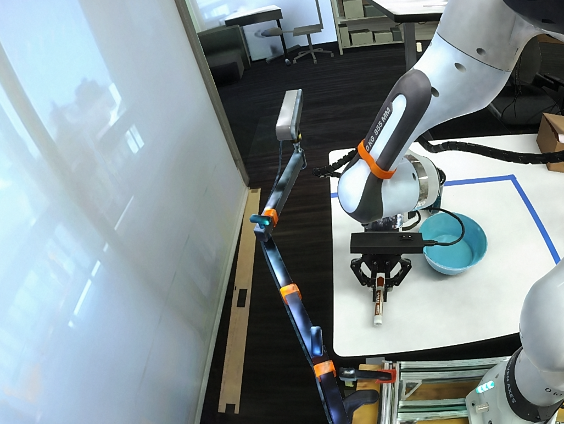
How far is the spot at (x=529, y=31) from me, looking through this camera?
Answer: 22.3 cm
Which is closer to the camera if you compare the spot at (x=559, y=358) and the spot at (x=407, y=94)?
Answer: the spot at (x=559, y=358)
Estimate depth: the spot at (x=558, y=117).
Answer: 81.0 cm
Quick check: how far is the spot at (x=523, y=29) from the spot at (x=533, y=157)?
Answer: 13.6 cm
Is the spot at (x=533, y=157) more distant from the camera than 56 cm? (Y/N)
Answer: N
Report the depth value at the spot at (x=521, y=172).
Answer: 84.7 cm
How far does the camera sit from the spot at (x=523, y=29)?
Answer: 22.3 cm
